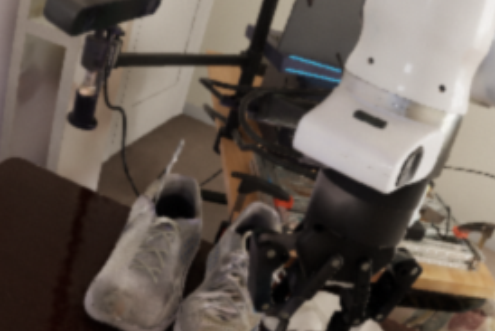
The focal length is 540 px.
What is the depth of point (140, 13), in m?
0.526
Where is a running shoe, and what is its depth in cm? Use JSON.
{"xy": [152, 284], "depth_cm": 62.2}
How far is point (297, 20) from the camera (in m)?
1.127
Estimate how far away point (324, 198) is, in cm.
35.3
